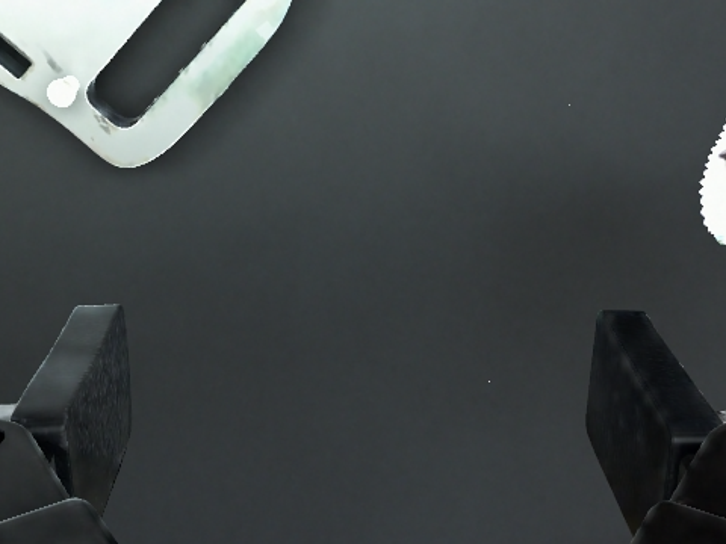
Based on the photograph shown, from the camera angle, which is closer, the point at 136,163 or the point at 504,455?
the point at 136,163

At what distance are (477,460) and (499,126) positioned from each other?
197 mm

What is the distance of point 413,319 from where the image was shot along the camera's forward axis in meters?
0.543

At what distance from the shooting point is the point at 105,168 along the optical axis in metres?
0.499

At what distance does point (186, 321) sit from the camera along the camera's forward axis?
53.4 cm

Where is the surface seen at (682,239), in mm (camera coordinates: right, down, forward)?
(170, -17, 535)

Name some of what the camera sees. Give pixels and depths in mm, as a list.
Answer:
- white metal plate (99, 30): 453 mm

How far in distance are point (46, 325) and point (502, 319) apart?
24.7cm

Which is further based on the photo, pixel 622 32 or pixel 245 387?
pixel 245 387

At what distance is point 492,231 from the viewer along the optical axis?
20.72 inches

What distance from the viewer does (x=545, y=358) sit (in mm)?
557

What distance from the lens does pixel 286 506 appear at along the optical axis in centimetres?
58.3

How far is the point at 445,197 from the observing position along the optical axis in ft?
1.697

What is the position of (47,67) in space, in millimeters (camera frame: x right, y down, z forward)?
(-147, -95, 458)

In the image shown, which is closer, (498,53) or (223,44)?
(223,44)

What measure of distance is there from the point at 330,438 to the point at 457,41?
232 mm

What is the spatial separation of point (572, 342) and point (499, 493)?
104mm

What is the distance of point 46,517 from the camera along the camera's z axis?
0.087 m
